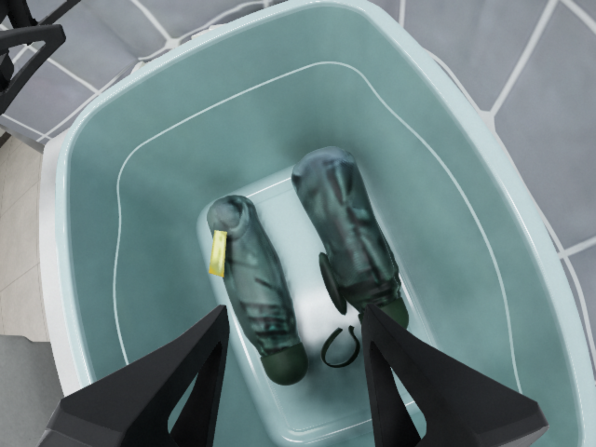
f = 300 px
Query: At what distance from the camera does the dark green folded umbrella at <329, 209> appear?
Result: I'd estimate 239 millimeters.
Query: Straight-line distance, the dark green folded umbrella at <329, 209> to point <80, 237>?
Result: Estimated: 181 millimeters.
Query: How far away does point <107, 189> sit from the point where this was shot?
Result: Its depth is about 175 millimeters.
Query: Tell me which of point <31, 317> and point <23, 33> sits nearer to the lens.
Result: Point <23, 33> is the nearer one.
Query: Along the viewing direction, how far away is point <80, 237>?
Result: Around 135 millimeters.
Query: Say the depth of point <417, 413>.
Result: Estimated at 209 millimeters.
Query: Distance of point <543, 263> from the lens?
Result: The camera is 86 millimeters from point <543, 263>.
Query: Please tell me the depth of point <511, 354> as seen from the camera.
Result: 117 millimeters or so.
